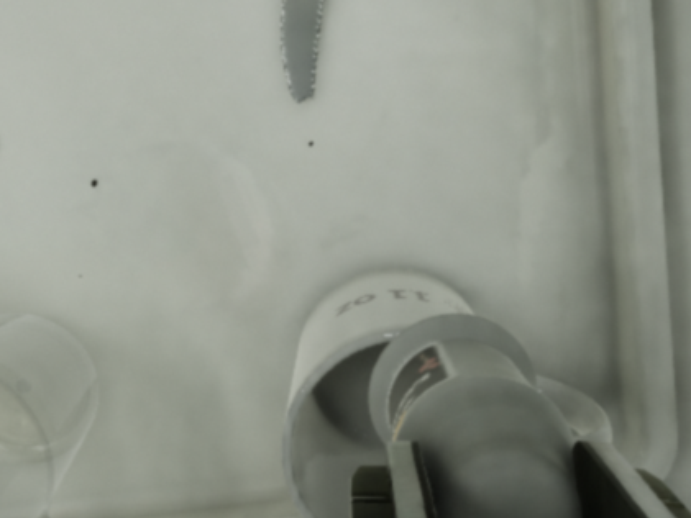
### Tell me if pixel (248, 384) is farther away than the grey container located at (445, 394).
a: No
b: Yes
b: Yes

### Distance of pixel (325, 468) from the lens?
a: 23.8 inches
b: 11.9 inches
b: 11.9 inches

### How long would a straight line from the grey container located at (445, 394) to pixel (617, 51) be?
a: 7.6 inches
b: 16.4 inches
a: 7.6 inches

### Estimate the distance between the camera and pixel (118, 189).
a: 6.1 inches
b: 13.3 inches
b: 13.3 inches

### which one closer to camera, pixel (617, 51) or pixel (289, 487)?
a: pixel (289, 487)
b: pixel (617, 51)
a: pixel (289, 487)

### What's the depth to pixel (273, 151)?
a: 13.2 inches
b: 7.0 inches
c: 46.6 inches
d: 24.8 inches
a: 13.2 inches

